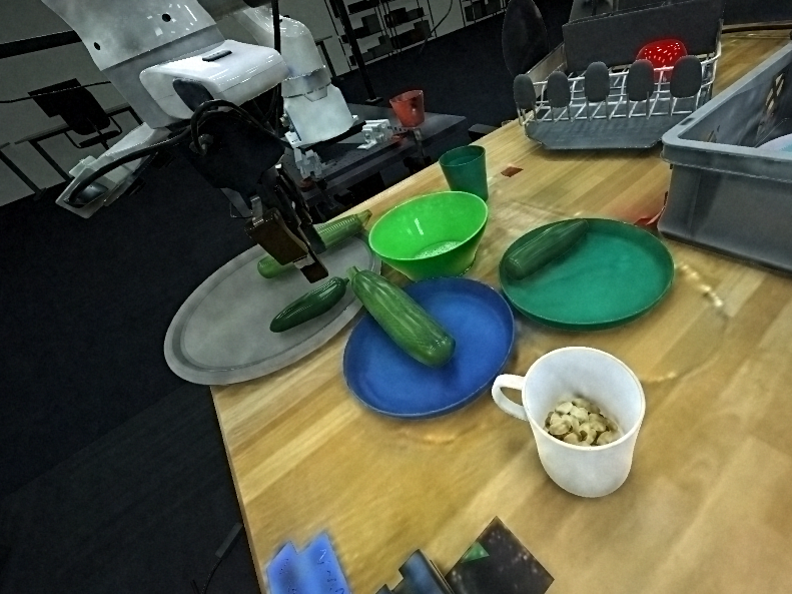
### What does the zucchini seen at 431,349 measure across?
Approximately 1.7 inches.

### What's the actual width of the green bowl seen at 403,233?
Approximately 5.9 inches.

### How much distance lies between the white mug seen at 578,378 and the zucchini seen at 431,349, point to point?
Approximately 5.3 inches.

